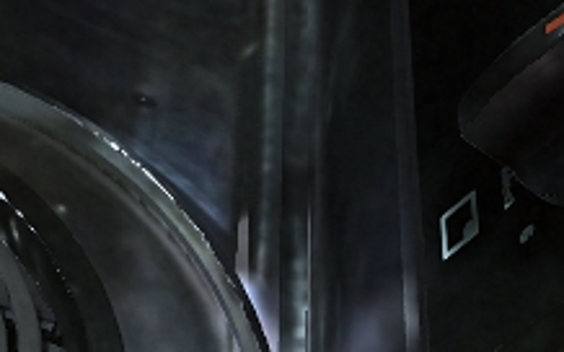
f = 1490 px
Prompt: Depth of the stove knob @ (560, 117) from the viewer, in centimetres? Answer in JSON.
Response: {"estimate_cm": 34.0}

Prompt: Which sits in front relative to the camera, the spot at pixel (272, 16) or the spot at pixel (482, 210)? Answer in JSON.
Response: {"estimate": "spot at pixel (482, 210)"}

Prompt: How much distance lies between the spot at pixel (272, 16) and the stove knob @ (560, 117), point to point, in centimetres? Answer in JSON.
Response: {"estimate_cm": 32.5}

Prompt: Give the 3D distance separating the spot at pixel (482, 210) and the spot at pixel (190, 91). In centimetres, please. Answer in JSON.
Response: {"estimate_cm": 26.7}

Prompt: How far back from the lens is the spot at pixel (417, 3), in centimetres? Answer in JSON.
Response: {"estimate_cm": 44.5}

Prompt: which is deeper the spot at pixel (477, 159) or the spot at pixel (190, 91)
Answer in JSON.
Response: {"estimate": "spot at pixel (190, 91)"}

